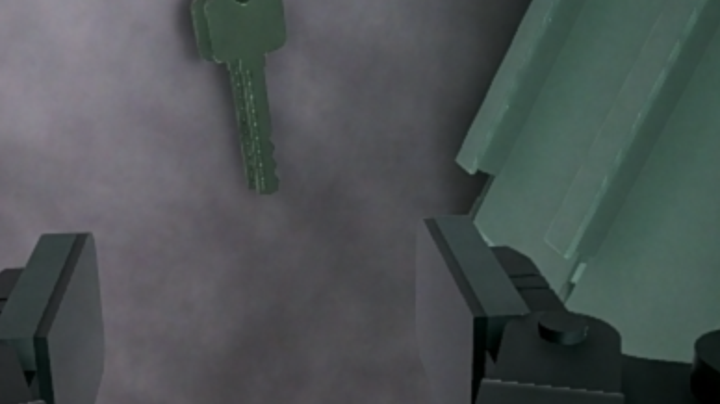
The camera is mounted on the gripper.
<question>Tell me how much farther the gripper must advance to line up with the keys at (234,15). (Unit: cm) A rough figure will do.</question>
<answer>Roughly 13 cm.</answer>
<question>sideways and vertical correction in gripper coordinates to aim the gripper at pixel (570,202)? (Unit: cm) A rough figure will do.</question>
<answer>7 cm to the right; 2 cm down.</answer>
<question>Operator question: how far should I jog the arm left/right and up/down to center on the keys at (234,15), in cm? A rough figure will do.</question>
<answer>0 cm to the left; 2 cm up.</answer>
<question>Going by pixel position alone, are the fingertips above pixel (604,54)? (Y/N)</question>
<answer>N.</answer>
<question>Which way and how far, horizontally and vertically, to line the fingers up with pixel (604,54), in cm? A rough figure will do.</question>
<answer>9 cm to the right; 1 cm up.</answer>
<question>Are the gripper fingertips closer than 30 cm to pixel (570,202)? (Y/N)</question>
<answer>Y.</answer>
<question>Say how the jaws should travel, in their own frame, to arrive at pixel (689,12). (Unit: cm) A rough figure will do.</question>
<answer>9 cm to the right; 3 cm up; 9 cm forward.</answer>
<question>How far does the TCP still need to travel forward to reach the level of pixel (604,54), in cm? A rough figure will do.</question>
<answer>Roughly 13 cm.</answer>
